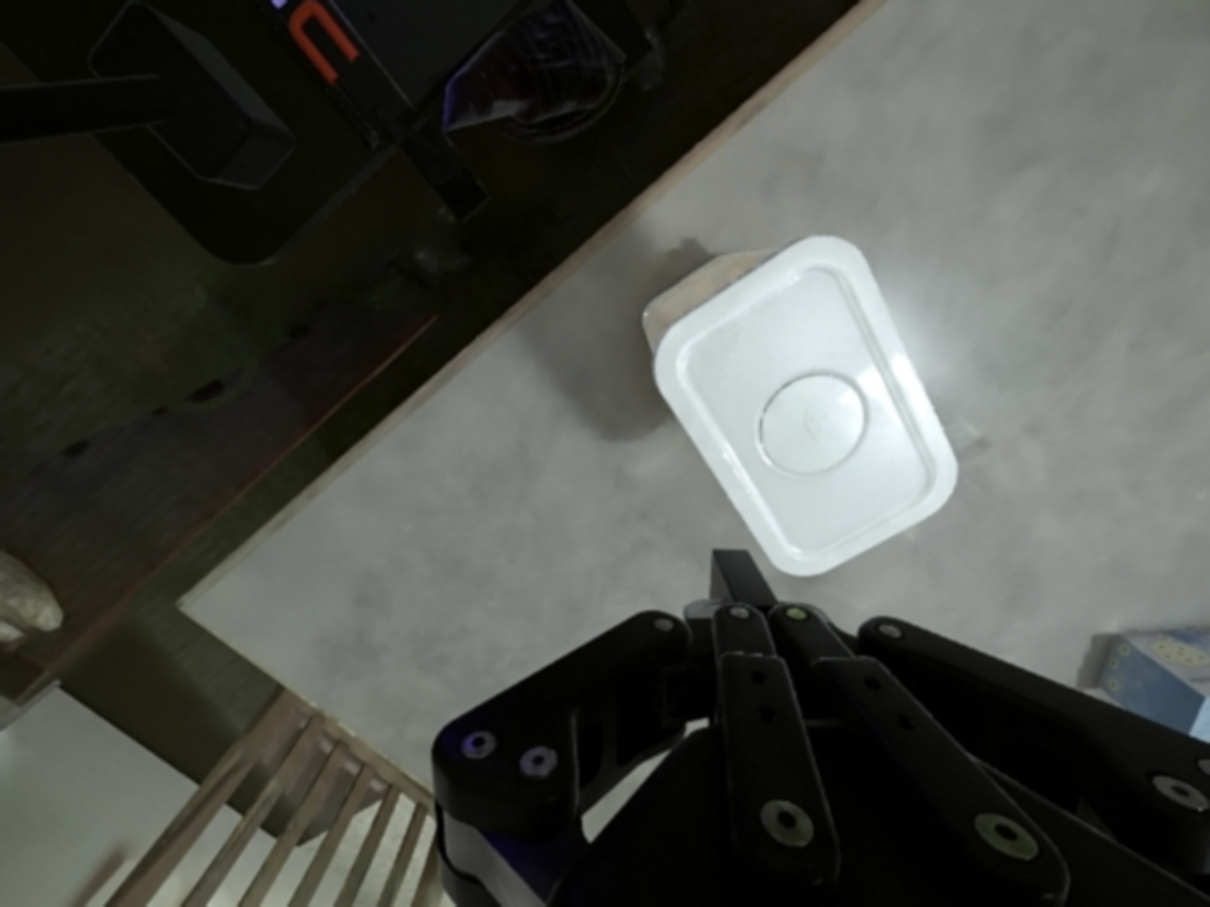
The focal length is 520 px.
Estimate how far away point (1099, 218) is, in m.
0.37
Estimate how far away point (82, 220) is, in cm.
103.3
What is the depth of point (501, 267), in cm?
108.3
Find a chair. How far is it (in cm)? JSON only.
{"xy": [174, 836], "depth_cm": 60.7}
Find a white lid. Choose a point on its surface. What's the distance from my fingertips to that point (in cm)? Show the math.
Where the fingertips would meet: at (729, 579), depth ≈ 16.5 cm
White lid: at (834, 480), depth ≈ 26.6 cm
Ahead = object depth − fingertip depth = 26.6 − 16.5 = 10.1 cm
Right of the fingertips ≈ 7.8 cm
Down from the fingertips ≈ -2.6 cm
Straight-line distance = √(ahead² + right² + down²) = √(10.1² + 7.8² + (-2.6)²) = 13.0 cm
